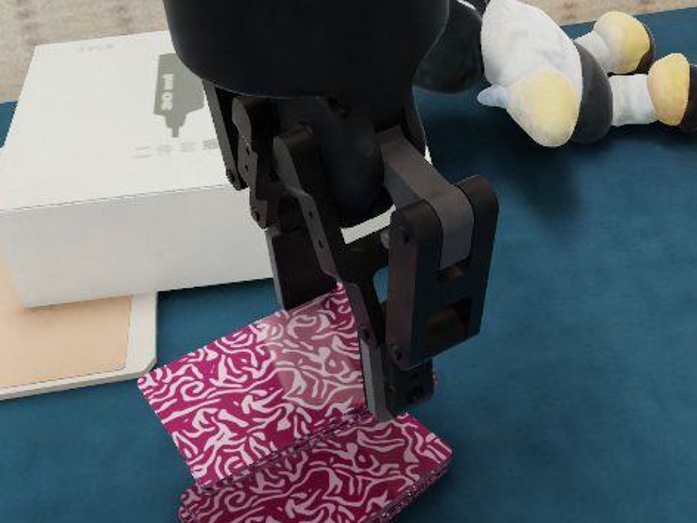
Prompt: Okay, pixel (25, 127) versus pixel (377, 188): which one's closer to the camera?
Response: pixel (377, 188)

Prompt: Is pixel (331, 158) at a shallower depth than pixel (259, 180)?
Response: Yes.

Prompt: If you measured straight from pixel (188, 111) to pixel (259, 180) with a ruler, what would you get? (in cm)
Response: 18.2

Prompt: Is pixel (462, 262) out past 50 cm from the camera?
Response: No.

Prompt: how far behind pixel (268, 374), depth-wise, is pixel (188, 111)? (in cm)
Response: 14.1

